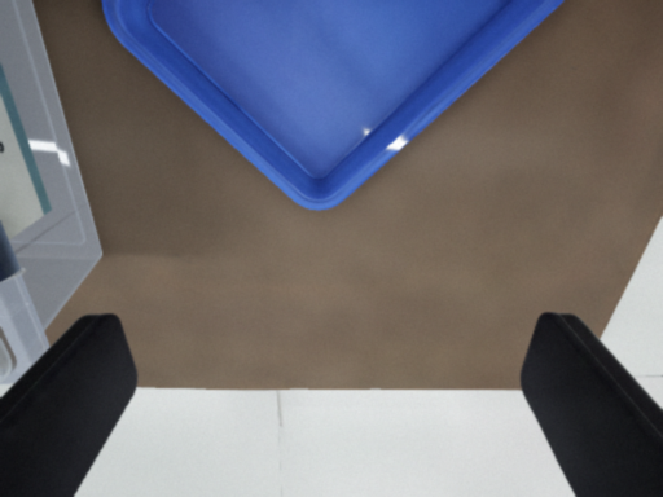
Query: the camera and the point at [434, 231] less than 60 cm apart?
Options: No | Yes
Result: Yes
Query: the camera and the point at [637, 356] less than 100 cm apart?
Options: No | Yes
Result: Yes
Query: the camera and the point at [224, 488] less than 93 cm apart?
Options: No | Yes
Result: Yes
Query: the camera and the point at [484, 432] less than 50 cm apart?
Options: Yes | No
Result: No
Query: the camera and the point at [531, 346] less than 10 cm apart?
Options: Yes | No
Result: Yes
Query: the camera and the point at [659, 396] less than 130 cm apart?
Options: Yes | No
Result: Yes
